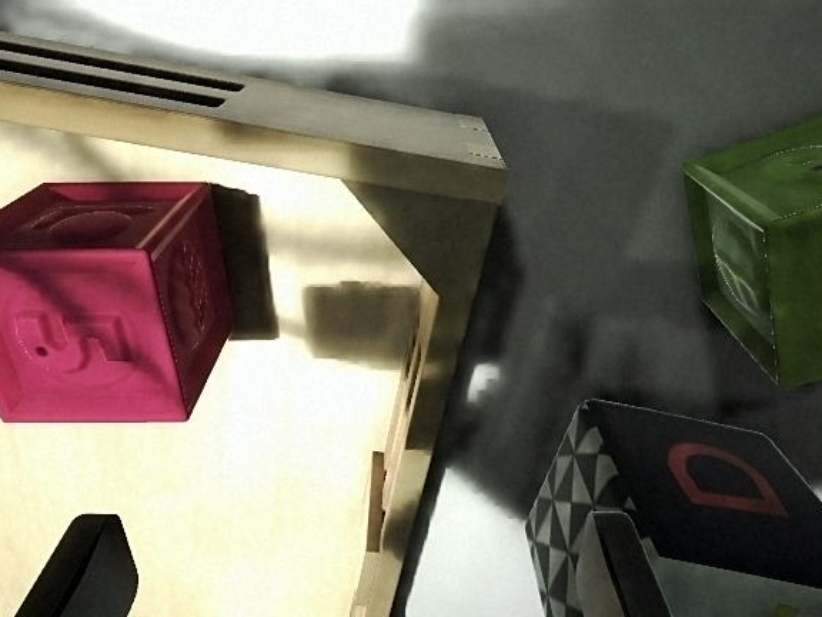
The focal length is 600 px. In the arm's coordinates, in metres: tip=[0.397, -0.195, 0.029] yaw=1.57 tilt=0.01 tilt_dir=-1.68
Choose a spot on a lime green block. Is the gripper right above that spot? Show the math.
Lime green block: at (821, 237)
Where the gripper would land: (379, 282)
Offset right in the image ≈ 0.114 m
Offset up in the image ≈ 0.036 m
Image right, in the arm's axes = (cos(yaw), sin(yaw)) = (cos(1.57), sin(1.57)) = (0.001, 1.000)
Image up, in the arm's axes = (-sin(yaw), cos(yaw)) = (-1.000, 0.001)
Move = offset right × image right + offset up × image up = 0.114 × (0.001, 1.000) + 0.036 × (-1.000, 0.001) = (-0.036, 0.114) m
Goal = tip + move = (0.397, -0.195) + (-0.036, 0.114) = (0.361, -0.081) m
Length of the move = √((-0.036)² + 0.114²) = 0.120 m
Lined up (within 0.02 m)? 0.120 ≥ 0.02, so no
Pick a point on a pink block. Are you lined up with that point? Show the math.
Pink block: at (130, 266)
Where the gripper would land: (379, 282)
Offset right in the image ≈ -0.059 m
Offset up in the image ≈ 0.031 m
Image right, in the arm's axes = (cos(yaw), sin(yaw)) = (cos(1.57), sin(1.57)) = (0.001, 1.000)
Image up, in the arm's axes = (-sin(yaw), cos(yaw)) = (-1.000, 0.001)
Move = offset right × image right + offset up × image up = -0.059 × (0.001, 1.000) + 0.031 × (-1.000, 0.001) = (-0.031, -0.059) m
Goal = tip + move = (0.397, -0.195) + (-0.031, -0.059) = (0.366, -0.254) m
Length of the move = √((-0.031)² + (-0.059)²) = 0.067 m
Lined up (within 0.02 m)? 0.067 ≥ 0.02, so no
